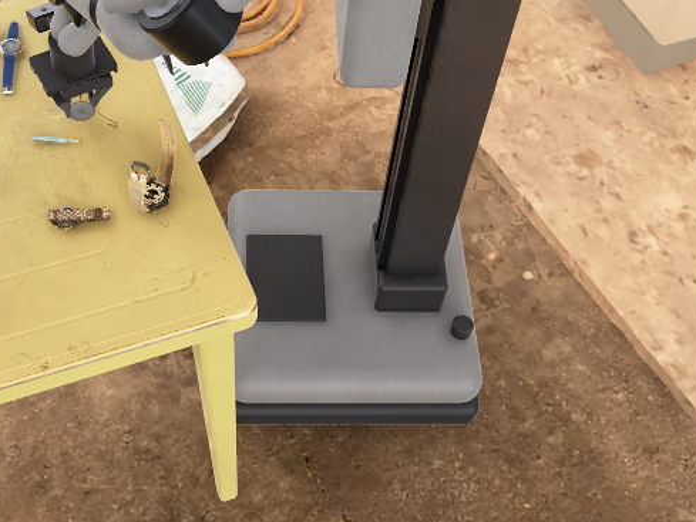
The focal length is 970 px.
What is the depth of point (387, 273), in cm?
177.6
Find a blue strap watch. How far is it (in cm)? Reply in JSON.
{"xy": [10, 54], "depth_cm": 146.0}
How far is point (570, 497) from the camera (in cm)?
183.4
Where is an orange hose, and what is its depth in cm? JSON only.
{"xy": [282, 29], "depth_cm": 249.4}
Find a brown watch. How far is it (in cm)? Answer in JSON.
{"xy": [57, 219], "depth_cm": 128.6}
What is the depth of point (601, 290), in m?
2.056
